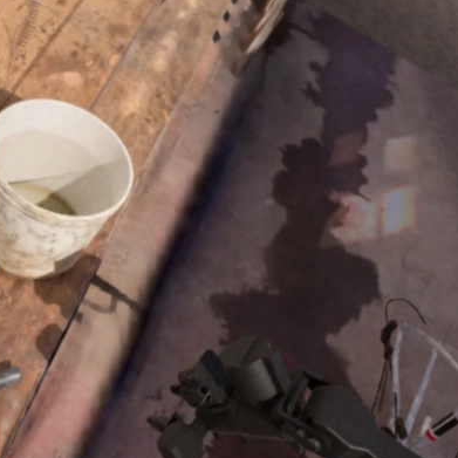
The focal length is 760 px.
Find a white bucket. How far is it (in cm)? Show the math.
Pixel: (32, 195)
Endpoints: (40, 278), (68, 103)
Size in pixels = √((68 - 40)² + (278 - 103)²) = 177 px
Real size ≈ 28.3 cm
Depth = focal length × real size / size in pixels = 760 × 28.3 / 177 = 121.5 cm
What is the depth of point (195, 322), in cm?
254.3
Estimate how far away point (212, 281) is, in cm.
266.2
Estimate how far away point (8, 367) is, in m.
1.152
